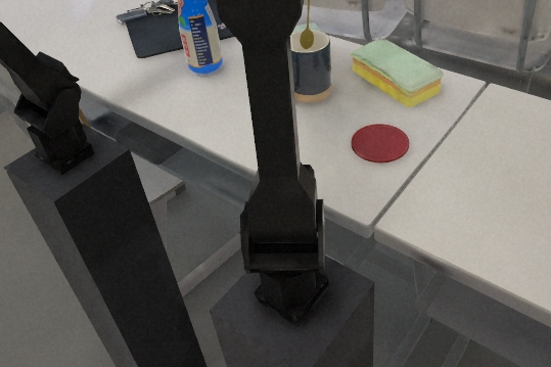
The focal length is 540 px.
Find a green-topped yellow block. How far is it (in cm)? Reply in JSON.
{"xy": [392, 70], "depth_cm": 92.2}
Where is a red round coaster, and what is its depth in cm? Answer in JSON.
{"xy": [373, 150], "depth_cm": 82.4}
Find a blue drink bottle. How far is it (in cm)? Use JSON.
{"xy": [207, 51], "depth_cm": 99.9}
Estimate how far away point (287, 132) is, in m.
0.503
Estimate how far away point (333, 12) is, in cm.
199.4
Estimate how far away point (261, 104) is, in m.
0.489
